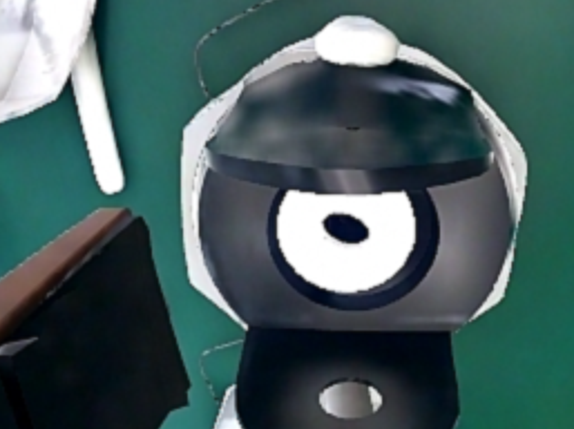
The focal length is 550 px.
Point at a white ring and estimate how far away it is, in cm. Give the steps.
Position in the image: (318, 253)
Endpoints: (279, 240), (412, 243)
Size in the image = √((412 − 279)² + (243 − 240)²) = 133 px
Physical size ≈ 4.2 cm
Distance = focal length × physical size ÷ size in the image = 550 × 4.2 ÷ 133 = 17.4 cm
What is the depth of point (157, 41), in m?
0.222
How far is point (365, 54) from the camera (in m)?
0.090
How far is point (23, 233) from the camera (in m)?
0.254
